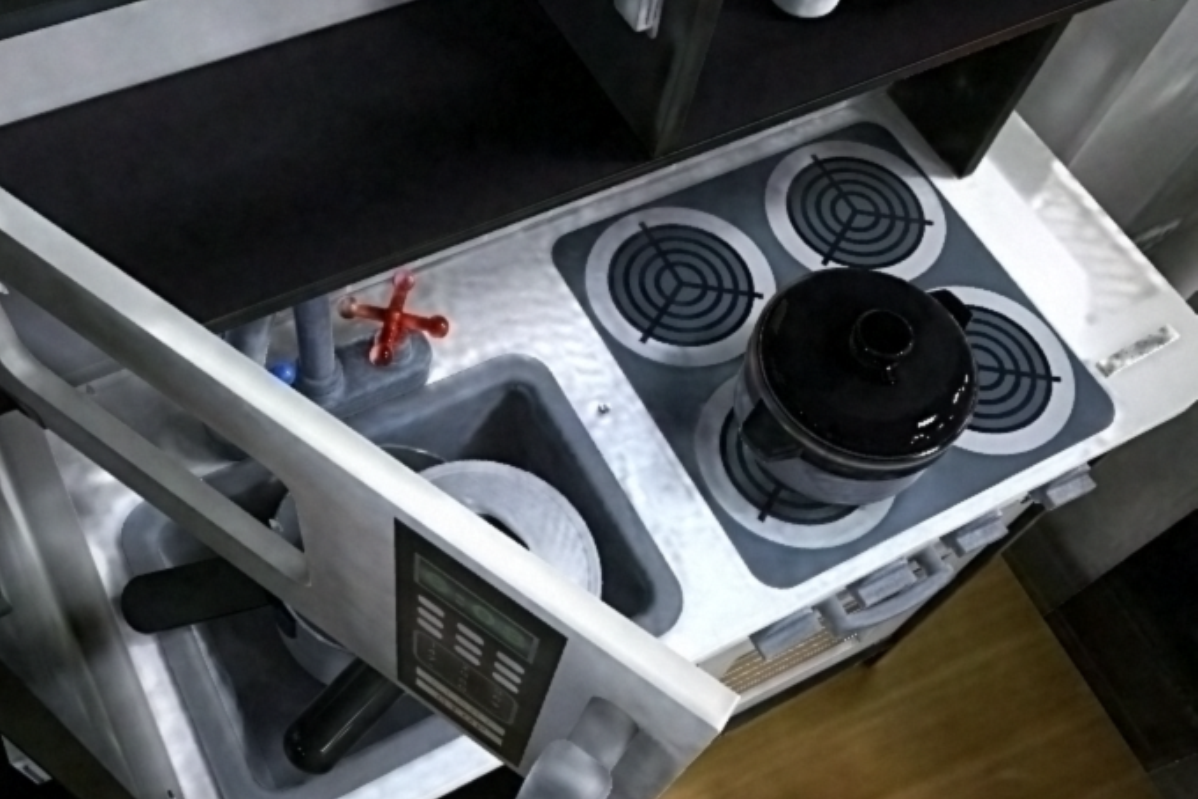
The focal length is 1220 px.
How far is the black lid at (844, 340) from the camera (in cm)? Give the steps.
Physical size ~ 11.6 cm
Opposite edges: (790, 286), (946, 442)
Size in the image = sqrt((946 - 790)**2 + (442 - 286)**2) = 221 px
Depth = focal length * physical size / size in the image = 1220 * 11.6 / 221 = 64.0 cm
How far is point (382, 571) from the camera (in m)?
0.315
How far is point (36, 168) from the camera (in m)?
0.490
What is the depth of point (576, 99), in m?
0.531
